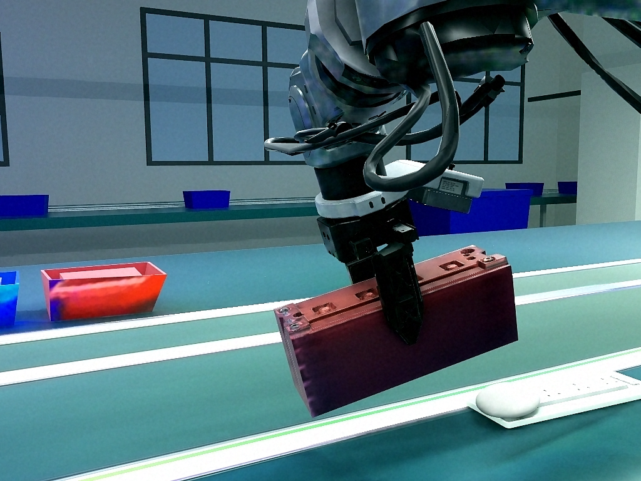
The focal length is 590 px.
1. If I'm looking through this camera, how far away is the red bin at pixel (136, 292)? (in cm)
86.2 cm
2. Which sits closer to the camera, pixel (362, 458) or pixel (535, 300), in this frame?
pixel (362, 458)
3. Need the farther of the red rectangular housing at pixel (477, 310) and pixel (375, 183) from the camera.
the red rectangular housing at pixel (477, 310)
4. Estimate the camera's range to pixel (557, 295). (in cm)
97.8 cm
